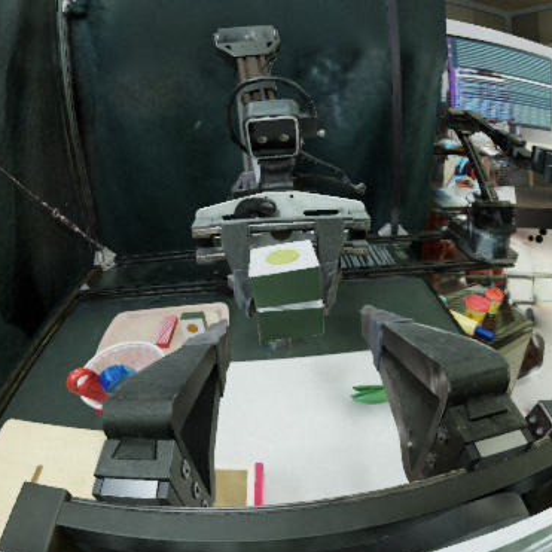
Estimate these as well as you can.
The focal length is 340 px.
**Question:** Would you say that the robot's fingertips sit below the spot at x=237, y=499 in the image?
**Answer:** no

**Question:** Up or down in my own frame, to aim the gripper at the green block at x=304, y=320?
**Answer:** down

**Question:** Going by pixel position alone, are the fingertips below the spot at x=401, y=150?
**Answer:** yes

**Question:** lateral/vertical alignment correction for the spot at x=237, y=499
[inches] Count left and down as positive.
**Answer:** 1.8, 8.1

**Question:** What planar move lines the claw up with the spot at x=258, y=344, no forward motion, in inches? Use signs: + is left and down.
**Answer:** 1.0, 9.4

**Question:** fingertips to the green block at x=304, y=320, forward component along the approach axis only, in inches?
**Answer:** 1.2

